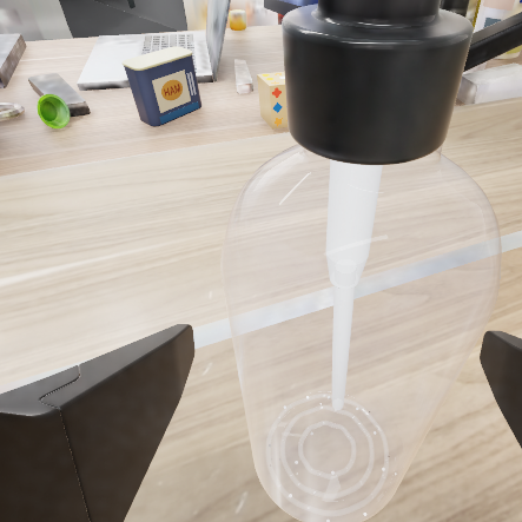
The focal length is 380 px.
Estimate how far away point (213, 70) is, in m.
0.70
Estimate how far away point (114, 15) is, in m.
1.50
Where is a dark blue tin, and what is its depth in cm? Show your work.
Pixel: (171, 98)
Endpoints: (133, 95), (196, 77)
Span in pixels = sqrt((196 - 133)**2 + (95 - 77)**2) = 66 px
Actual span ~ 9.8 cm
Depth = focal length * actual span / span in pixels = 380 * 9.8 / 66 = 56.4 cm
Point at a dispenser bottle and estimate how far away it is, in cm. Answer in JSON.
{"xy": [375, 337], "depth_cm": 7.1}
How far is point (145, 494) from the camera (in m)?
0.17
